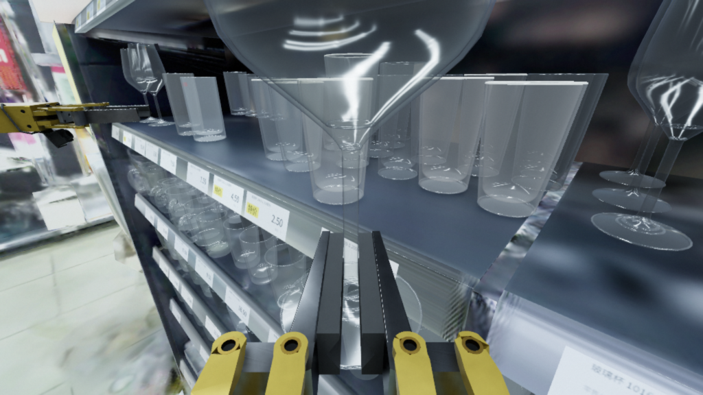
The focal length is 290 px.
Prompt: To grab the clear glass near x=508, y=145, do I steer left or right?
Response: right

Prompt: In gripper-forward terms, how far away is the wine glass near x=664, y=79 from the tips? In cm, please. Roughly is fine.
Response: around 9 cm

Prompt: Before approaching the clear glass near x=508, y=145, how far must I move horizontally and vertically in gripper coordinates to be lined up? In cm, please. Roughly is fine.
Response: right by 14 cm / up by 3 cm

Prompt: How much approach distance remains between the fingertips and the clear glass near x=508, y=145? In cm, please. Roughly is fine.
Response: around 13 cm

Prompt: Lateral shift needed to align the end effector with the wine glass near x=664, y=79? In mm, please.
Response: right by 227 mm

